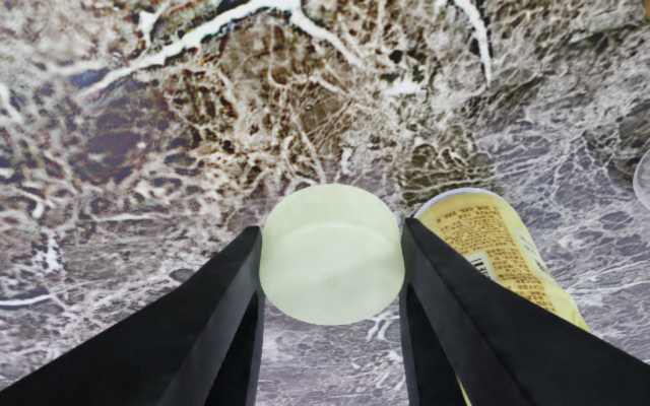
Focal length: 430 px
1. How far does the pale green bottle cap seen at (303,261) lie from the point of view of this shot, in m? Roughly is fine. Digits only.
0.08
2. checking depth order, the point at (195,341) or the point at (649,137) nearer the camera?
point at (195,341)
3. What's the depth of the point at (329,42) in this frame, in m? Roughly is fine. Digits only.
0.19
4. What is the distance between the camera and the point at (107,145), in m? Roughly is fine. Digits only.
0.21
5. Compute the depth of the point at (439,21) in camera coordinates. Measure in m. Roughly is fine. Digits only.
0.18
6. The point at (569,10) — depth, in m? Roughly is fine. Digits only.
0.18
